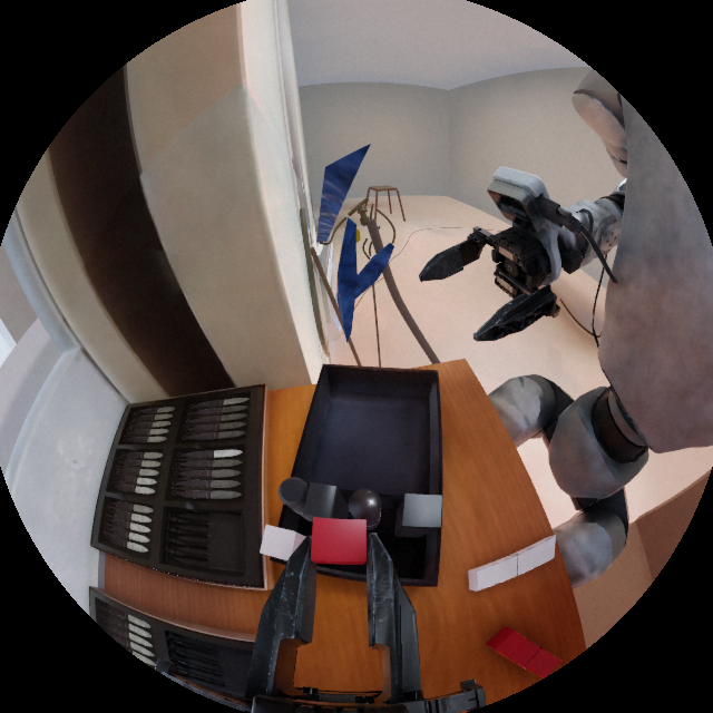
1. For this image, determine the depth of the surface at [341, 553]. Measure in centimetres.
Depth: 8.0 cm.
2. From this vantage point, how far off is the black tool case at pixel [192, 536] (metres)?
0.167 m.
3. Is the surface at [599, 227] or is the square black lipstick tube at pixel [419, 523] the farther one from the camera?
The surface at [599, 227].
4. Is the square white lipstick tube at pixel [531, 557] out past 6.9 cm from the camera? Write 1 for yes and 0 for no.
1
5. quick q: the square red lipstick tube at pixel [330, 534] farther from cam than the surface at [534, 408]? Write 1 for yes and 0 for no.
0
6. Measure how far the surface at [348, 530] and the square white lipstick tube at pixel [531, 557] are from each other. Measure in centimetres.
About 18.3 cm apart.
